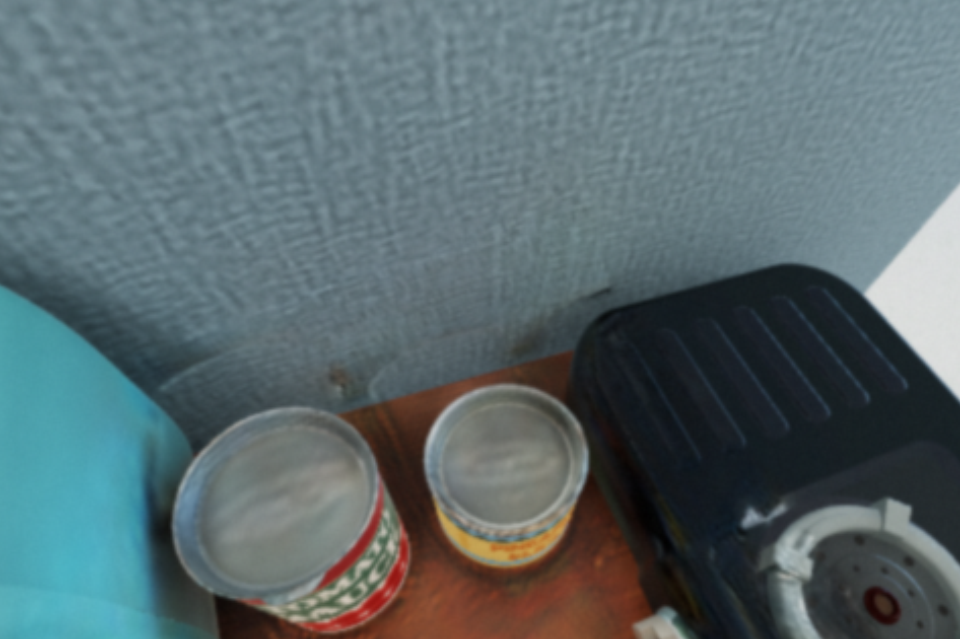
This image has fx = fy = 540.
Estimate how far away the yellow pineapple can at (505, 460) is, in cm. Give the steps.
Physical span ≈ 8.1 cm
Edges: (467, 557), (535, 387)
Span in the image = √((535 − 467)² + (557 − 387)²) = 183 px
Distance from the camera = focal length × physical span / span in the image = 540 × 8.1 / 183 = 23.9 cm
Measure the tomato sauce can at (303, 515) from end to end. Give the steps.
Physical span ≈ 9.1 cm
Edges: (186, 471), (409, 555)
Span in the image = √((409 − 186)² + (555 − 471)²) = 238 px
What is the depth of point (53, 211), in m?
0.158
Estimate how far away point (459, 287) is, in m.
0.249
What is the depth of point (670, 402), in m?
0.247
